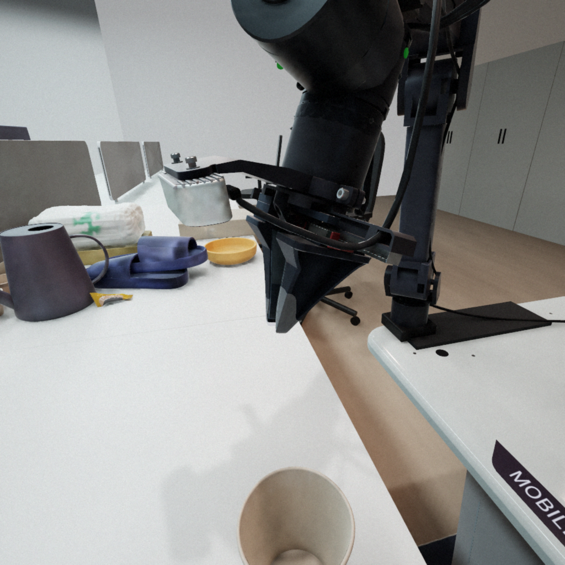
Which one is less deep in the scene, the bowl near (241, 249) or the snack bar near (103, 299)? the snack bar
Estimate the true distance between the slipper near (174, 249) and the surface at (342, 174). Measure in inches. 25.8 inches
Tell me which of the slipper near (174, 249) and the dark watering can near (28, 259) is more distant from the lens. the slipper
From this vantage point, how far off is the surface at (248, 522) (inches)? 8.7 inches
